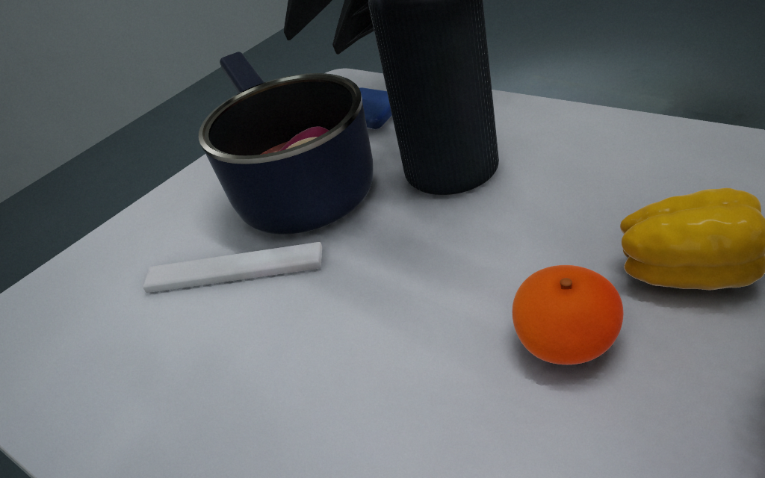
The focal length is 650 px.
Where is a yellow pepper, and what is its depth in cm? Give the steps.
Location: (698, 237)
Edge pixels: (690, 194), (698, 288)
Apparent span = √((698 - 690)² + (288 - 194)²) = 94 px
Physical span ≈ 6.8 cm
Depth = focal length · physical span / apparent span = 650 · 6.8 / 94 = 47.0 cm
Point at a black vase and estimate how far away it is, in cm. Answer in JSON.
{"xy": [424, 32], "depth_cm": 52.7}
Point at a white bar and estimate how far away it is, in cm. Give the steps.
Location: (175, 272)
Edge pixels: (145, 279), (321, 254)
Apparent span = √((321 - 145)² + (279 - 254)²) = 178 px
Physical span ≈ 17.0 cm
Depth = focal length · physical span / apparent span = 650 · 17.0 / 178 = 62.1 cm
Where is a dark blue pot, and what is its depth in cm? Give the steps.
Location: (310, 176)
Edge pixels: (199, 129), (372, 170)
Apparent span = √((372 - 199)² + (170 - 129)²) = 178 px
Physical span ≈ 17.2 cm
Depth = focal length · physical span / apparent span = 650 · 17.2 / 178 = 62.8 cm
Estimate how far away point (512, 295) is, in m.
0.51
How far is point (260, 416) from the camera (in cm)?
47.0
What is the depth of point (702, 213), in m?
0.45
